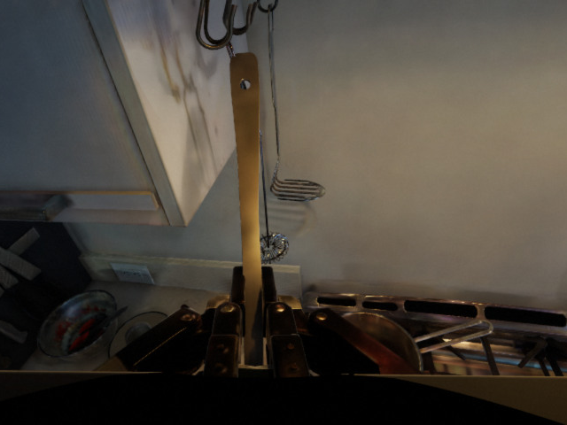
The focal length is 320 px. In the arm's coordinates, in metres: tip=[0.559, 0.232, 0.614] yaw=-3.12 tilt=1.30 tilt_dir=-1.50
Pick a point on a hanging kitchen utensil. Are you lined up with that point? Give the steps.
Hanging kitchen utensil: at (275, 94)
Going straight down, the gripper lands: below the image
Error right in the image ≈ 0.039 m
Error up in the image ≈ 0.320 m
Image right, in the arm's axes = (cos(yaw), sin(yaw)) = (cos(-3.12), sin(-3.12)) = (-1.000, -0.022)
Image up, in the arm's axes = (-sin(yaw), cos(yaw)) = (0.022, -1.000)
Move = error right × image right + error up × image up = 0.039 × (-1.000, -0.022) + 0.320 × (0.022, -1.000) = (-0.032, -0.321) m
Target = tip + move = (0.559, 0.232) + (-0.032, -0.321) = (0.527, -0.089) m
Length of the move = √((-0.032)² + (-0.321)²) = 0.323 m
Lined up (within 0.02 m)? 0.323 ≥ 0.02, so no
